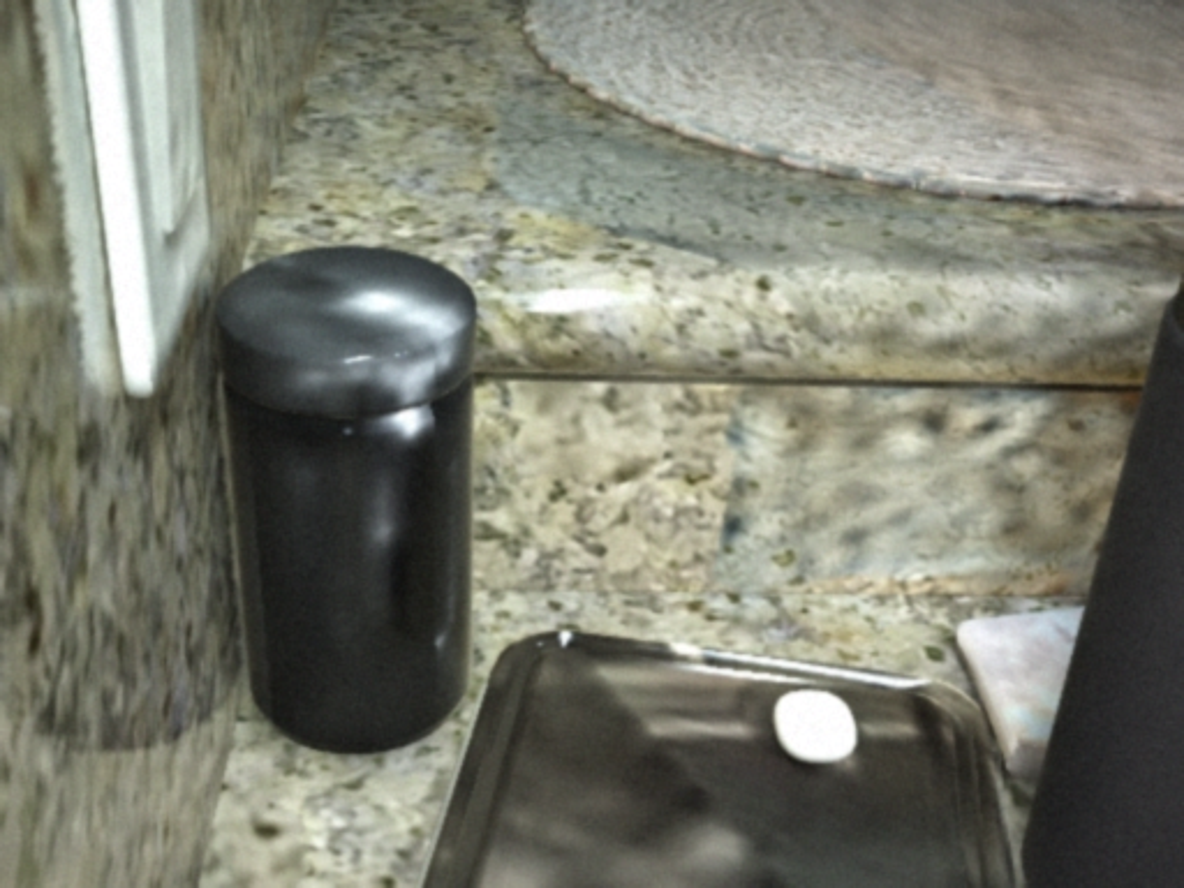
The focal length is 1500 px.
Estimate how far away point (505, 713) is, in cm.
34.4
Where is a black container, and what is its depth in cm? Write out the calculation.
Location: (348, 565)
Opposite edges: (344, 245), (344, 753)
Span in the image = 753 - 245 = 508 px
True span ≈ 14.1 cm
Distance = focal length · true span / span in the image = 1500 · 14.1 / 508 = 41.6 cm
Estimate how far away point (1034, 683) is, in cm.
44.7
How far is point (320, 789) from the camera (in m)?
0.41
